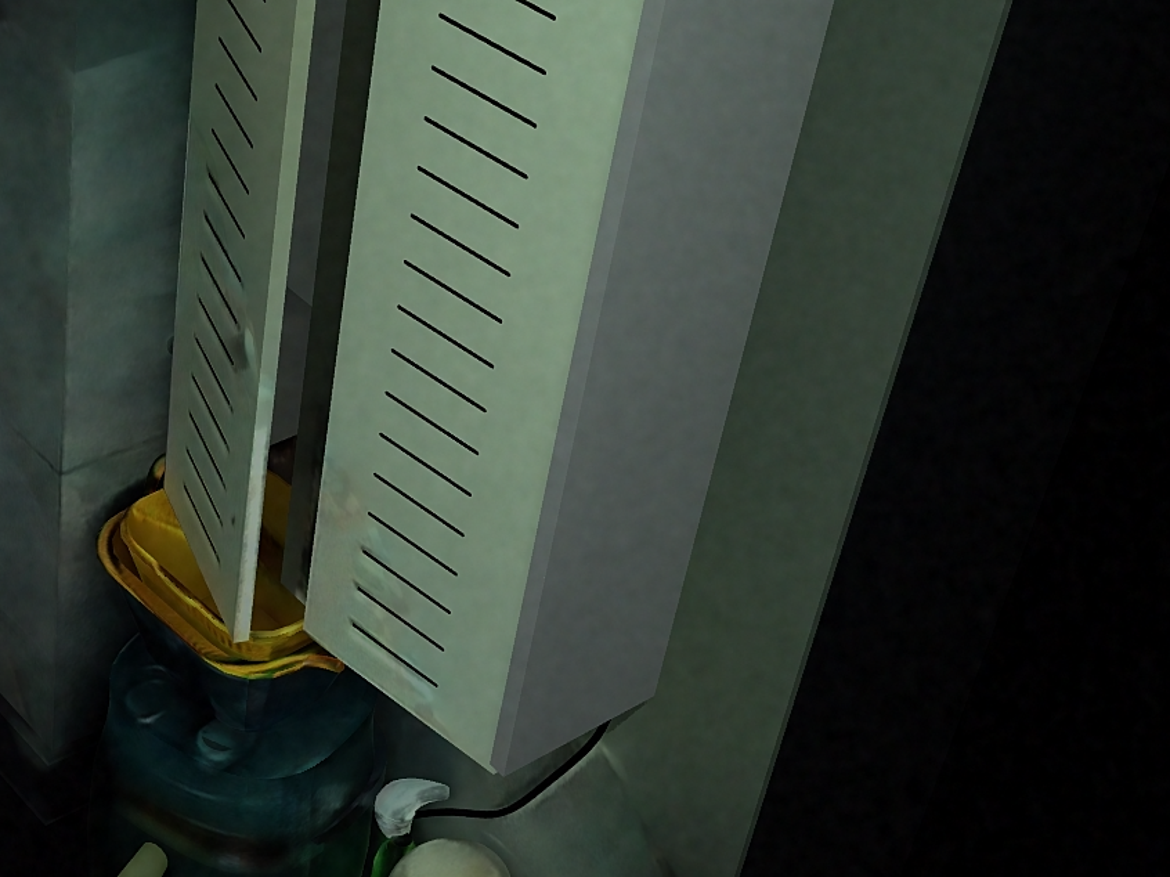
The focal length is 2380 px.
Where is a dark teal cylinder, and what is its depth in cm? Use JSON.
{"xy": [177, 825], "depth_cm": 193.5}
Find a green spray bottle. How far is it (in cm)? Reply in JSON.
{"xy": [404, 805], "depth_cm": 198.0}
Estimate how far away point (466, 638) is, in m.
1.645
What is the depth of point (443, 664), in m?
1.675
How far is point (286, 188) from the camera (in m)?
1.514
